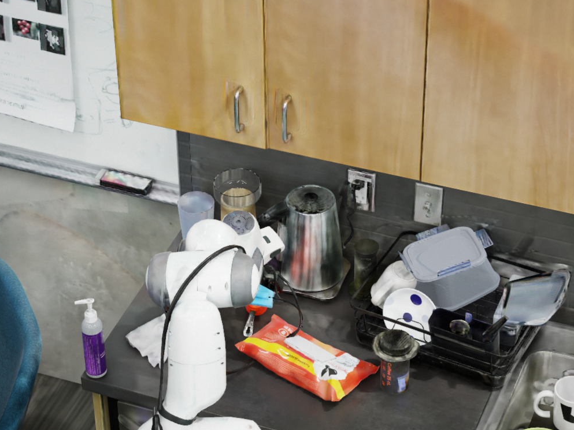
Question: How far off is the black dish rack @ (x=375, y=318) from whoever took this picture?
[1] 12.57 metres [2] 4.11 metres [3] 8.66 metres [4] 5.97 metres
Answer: [2] 4.11 metres

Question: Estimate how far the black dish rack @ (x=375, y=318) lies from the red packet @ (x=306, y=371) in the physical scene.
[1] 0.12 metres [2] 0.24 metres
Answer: [2] 0.24 metres

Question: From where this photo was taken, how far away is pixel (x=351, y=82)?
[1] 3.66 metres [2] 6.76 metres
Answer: [1] 3.66 metres

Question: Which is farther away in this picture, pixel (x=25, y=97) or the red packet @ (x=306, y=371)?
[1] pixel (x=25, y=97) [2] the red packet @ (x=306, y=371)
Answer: [1] pixel (x=25, y=97)

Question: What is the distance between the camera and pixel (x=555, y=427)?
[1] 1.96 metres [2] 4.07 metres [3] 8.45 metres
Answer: [2] 4.07 metres

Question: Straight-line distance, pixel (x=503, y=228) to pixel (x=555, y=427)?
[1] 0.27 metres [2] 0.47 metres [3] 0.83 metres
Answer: [2] 0.47 metres

